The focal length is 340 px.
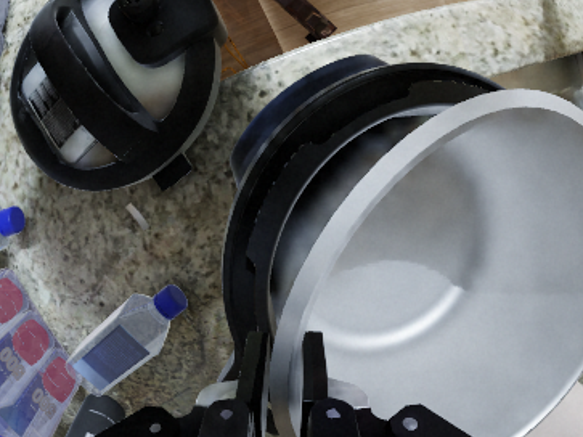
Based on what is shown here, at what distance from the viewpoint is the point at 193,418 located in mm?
75

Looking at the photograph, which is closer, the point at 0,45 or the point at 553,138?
the point at 553,138

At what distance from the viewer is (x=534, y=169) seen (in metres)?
0.157

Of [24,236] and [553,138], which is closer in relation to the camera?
[553,138]

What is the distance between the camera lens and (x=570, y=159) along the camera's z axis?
119 millimetres

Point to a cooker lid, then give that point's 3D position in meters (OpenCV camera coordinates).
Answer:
(84, 57), at (-0.172, -0.139, 0.225)

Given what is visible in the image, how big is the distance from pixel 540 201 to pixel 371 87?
12.9 cm

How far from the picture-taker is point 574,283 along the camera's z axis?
0.499 feet

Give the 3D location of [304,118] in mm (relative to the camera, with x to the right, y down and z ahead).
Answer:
(6, -43, 140)

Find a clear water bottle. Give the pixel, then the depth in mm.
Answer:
(143, 336), 303 mm

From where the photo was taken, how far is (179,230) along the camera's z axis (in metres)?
0.340

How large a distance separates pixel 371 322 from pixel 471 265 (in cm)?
9.6

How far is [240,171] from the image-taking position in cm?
17.0

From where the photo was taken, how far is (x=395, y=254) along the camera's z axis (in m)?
0.242

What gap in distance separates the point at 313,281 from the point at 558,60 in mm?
752

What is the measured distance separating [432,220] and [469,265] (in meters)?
0.057

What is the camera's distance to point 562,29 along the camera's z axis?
1.056 ft

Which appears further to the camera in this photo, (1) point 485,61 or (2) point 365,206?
(1) point 485,61

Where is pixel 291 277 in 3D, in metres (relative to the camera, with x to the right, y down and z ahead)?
(0.000, 0.021, 0.122)
